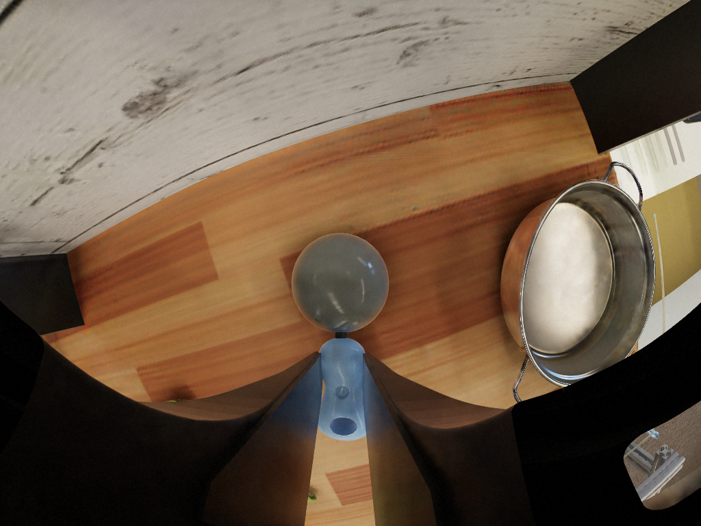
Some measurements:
Input: What's the depth to the silver metal vessel at pixel (602, 307) (centimetres)?
Output: About 13.8cm
Input: How far does the camera sit from the spot at pixel (122, 353) (centimetres)?
Output: About 13.8cm
Input: please estimate depth for the spot at pixel (166, 298)
[centimetres]
Output: About 13.6cm
Input: Order the spot at pixel (401, 222) and the spot at pixel (602, 409) by distance to the camera: which is closest?
Output: The spot at pixel (602, 409)
Input: Seen from the camera, which is farther off, the spot at pixel (309, 246) or the spot at pixel (327, 479)?
Output: The spot at pixel (327, 479)
Input: So how far away from us is the spot at pixel (25, 398) in this picture (centimetres)?
Output: About 1.8cm
